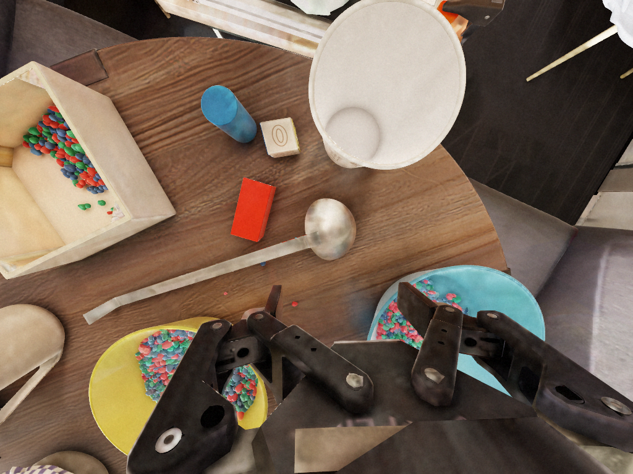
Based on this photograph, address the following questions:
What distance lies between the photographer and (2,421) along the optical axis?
213 mm

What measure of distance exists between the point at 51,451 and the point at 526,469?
1.850 ft

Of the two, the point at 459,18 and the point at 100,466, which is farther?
the point at 459,18

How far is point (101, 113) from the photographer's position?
198mm

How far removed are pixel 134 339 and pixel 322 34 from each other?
559 millimetres

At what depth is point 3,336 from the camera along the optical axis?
8.50 inches

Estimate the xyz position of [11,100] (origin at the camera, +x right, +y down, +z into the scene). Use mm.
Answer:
(-252, -112, 175)

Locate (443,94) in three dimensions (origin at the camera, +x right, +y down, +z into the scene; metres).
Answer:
(0.079, -0.089, 0.132)

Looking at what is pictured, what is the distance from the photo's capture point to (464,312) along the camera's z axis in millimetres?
264

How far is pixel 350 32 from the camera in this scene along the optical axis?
0.407 ft

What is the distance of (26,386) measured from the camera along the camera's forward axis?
244mm

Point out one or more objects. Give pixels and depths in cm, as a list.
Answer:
- red block (250, 205): 21.3 cm
- small white block (279, 132): 20.0 cm
- metal ladle (339, 237): 19.9 cm
- white mug (28, 344): 22.9 cm
- yellow bowl (110, 394): 22.3 cm
- paper cup (416, 95): 15.5 cm

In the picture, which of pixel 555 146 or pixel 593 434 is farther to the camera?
pixel 555 146

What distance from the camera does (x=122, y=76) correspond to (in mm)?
215

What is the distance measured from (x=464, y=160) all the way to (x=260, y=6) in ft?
4.189

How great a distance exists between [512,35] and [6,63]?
222.2 centimetres

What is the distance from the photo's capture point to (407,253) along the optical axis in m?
0.257

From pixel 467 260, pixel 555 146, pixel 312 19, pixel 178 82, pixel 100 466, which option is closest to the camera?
pixel 178 82
